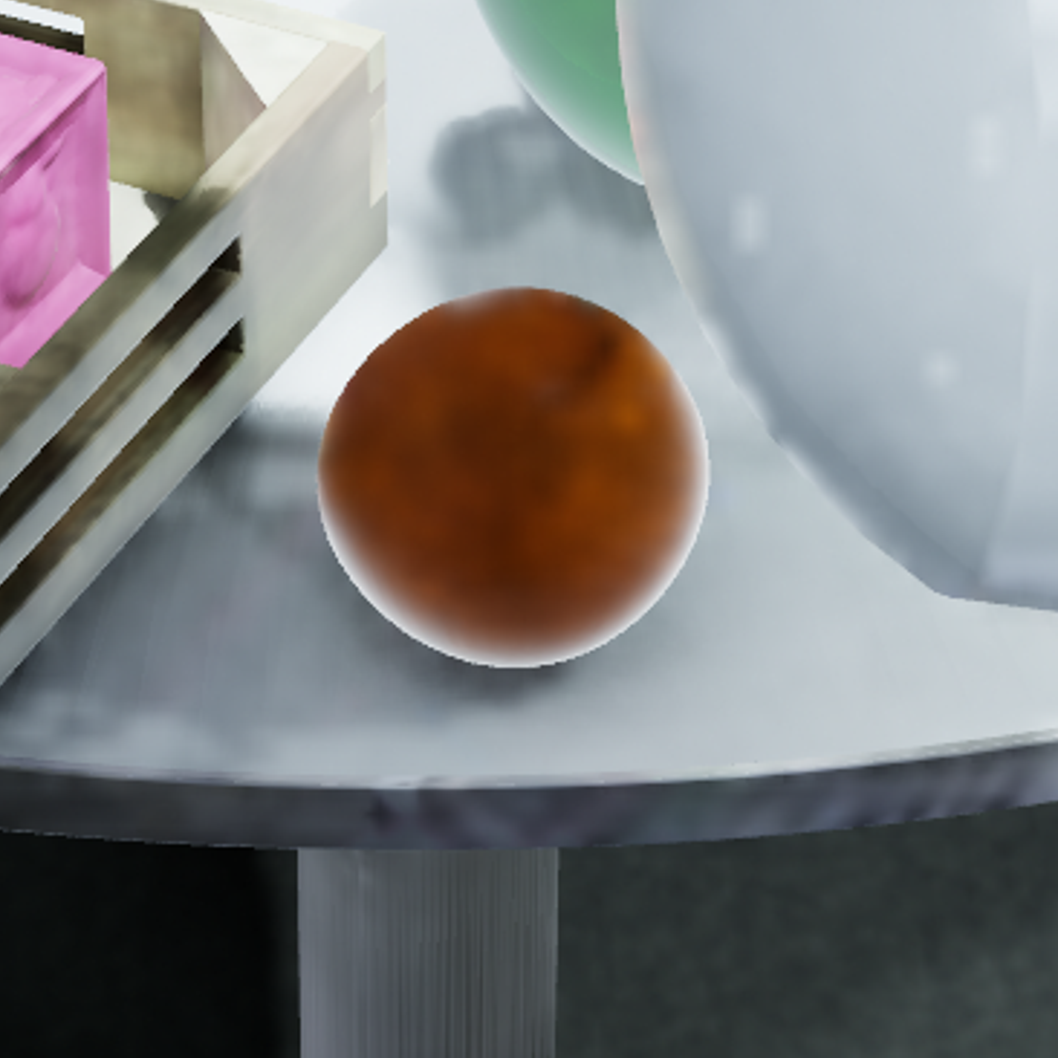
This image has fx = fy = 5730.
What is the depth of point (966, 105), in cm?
41.0
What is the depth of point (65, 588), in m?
1.087
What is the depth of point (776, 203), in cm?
42.8
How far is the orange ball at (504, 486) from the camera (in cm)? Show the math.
Physical size ~ 7.1 cm
Edge pixels: (379, 612), (649, 341)
Size in the image = sqrt((649 - 379)**2 + (612 - 341)**2) = 383 px
Depth = focal length * physical size / size in the image = 5730 * 7.1 / 383 = 106.2 cm
